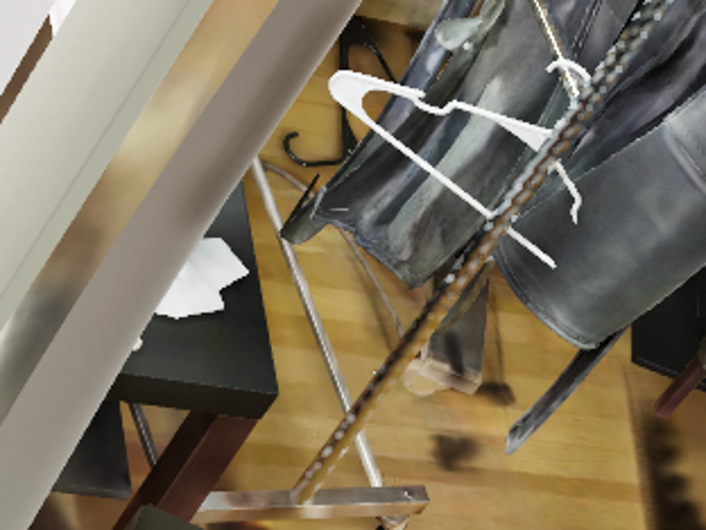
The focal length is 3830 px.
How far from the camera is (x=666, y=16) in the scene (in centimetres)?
394.9

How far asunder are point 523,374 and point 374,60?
526 millimetres

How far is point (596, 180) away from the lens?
4.085 meters

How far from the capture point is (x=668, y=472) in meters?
5.004

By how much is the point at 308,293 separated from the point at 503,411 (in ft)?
1.151

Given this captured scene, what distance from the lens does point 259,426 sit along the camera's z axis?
4733 millimetres

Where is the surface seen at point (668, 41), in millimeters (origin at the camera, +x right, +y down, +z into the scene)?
(326, -230, 3950)

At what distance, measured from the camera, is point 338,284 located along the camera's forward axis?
4946 mm

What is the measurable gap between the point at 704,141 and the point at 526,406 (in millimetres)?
1082

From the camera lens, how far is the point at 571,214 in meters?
4.131

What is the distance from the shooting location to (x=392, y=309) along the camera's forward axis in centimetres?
493.6

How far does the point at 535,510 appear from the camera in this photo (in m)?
4.854

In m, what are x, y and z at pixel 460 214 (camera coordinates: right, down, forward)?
(0.121, -0.057, 4.305)
